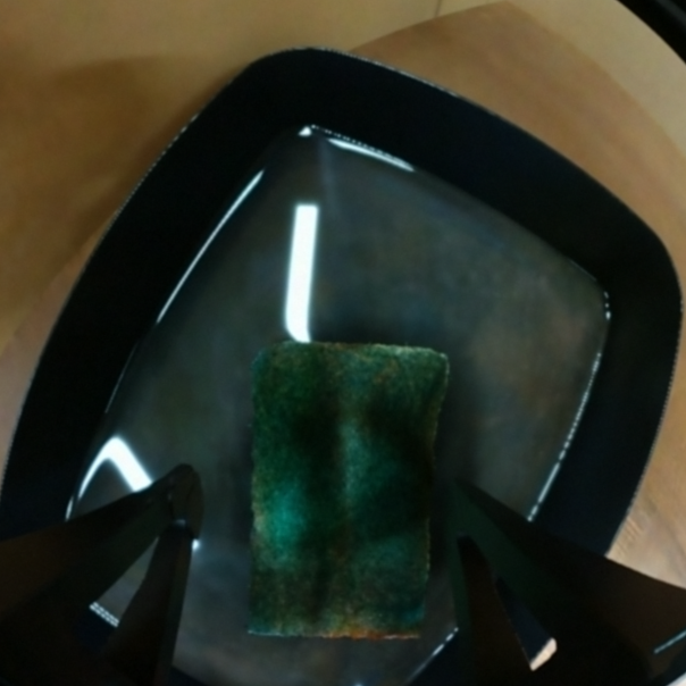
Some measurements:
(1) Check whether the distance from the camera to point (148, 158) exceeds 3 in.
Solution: Yes.
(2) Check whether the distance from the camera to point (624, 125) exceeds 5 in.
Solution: Yes.
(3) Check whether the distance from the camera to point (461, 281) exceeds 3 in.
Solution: Yes.
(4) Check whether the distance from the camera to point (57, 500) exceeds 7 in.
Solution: No.
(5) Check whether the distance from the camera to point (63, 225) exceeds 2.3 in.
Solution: Yes.
